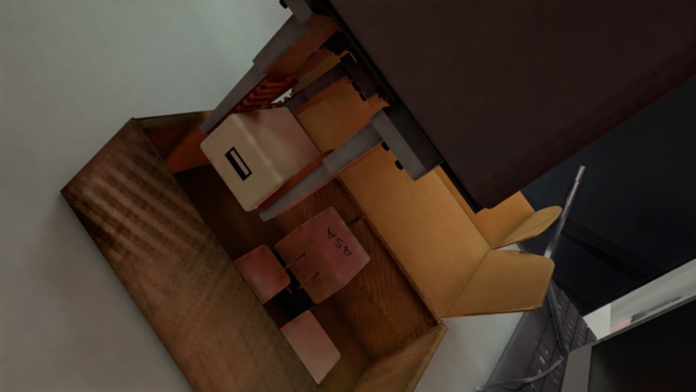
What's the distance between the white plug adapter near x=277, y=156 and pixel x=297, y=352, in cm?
10.6cm or so.
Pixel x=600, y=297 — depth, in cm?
Close to 74.4cm.
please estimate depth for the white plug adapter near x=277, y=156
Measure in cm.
I'd estimate 23.2cm.
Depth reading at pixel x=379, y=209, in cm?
The camera is 36.5cm from pixel x=379, y=209.
